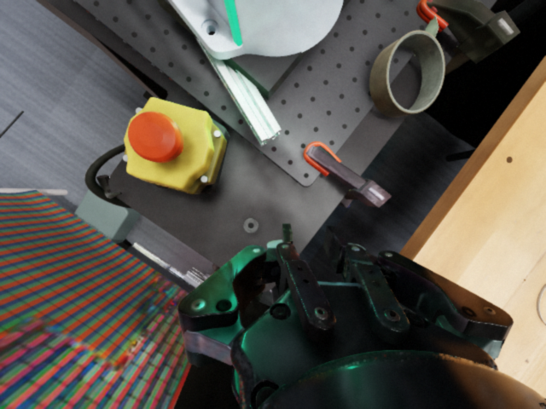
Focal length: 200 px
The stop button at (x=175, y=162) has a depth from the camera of 19 centimeters.
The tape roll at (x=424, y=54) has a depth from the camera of 24 centimeters.
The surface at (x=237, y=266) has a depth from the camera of 11 centimeters.
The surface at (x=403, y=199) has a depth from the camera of 114 centimeters.
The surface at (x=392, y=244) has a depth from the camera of 115 centimeters.
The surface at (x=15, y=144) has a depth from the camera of 102 centimeters.
